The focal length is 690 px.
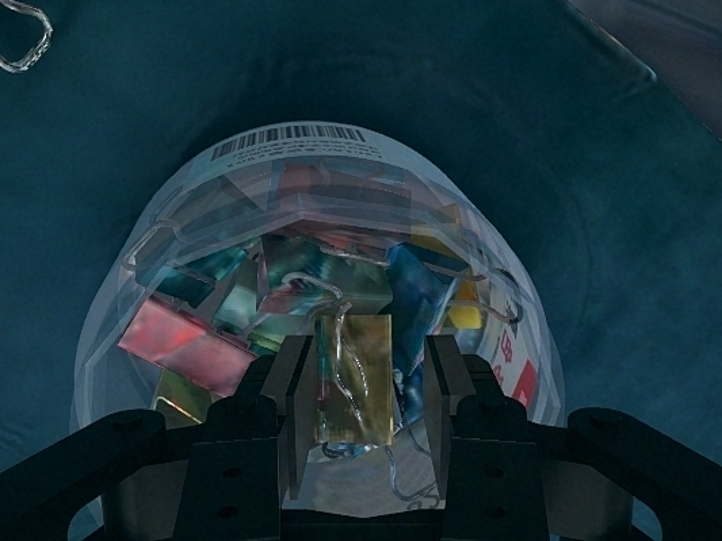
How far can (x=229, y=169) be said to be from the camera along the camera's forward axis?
5.33 inches

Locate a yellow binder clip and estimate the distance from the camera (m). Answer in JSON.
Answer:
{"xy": [350, 346], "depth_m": 0.172}

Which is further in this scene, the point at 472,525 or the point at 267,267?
the point at 267,267

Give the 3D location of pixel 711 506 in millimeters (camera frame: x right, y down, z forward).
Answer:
(47, 31, 90)

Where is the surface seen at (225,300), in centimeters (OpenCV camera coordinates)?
(-3.5, 0.8, 17.8)

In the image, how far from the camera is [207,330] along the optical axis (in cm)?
17.2

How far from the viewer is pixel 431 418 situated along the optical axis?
14.8cm

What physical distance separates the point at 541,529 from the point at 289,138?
100mm

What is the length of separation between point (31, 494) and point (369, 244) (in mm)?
101

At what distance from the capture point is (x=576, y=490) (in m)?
0.112

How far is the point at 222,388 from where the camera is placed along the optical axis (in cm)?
17.7

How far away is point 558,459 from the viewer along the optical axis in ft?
0.369

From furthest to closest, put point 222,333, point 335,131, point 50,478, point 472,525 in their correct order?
point 222,333
point 335,131
point 50,478
point 472,525

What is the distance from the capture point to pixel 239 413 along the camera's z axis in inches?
4.68

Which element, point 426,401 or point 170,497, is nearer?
point 170,497

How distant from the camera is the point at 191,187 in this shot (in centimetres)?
13.6

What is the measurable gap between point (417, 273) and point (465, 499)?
0.305ft

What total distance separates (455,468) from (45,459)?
0.062 metres
